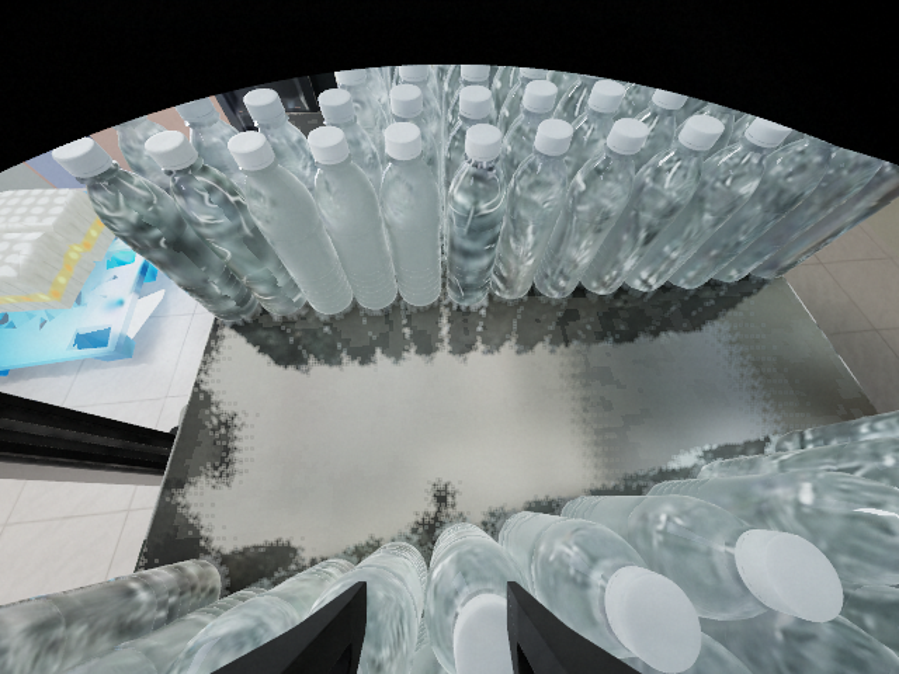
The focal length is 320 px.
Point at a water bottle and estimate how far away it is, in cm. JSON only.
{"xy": [422, 202], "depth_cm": 27.8}
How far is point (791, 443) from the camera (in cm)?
32.5
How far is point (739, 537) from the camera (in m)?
0.138
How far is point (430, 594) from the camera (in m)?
0.153
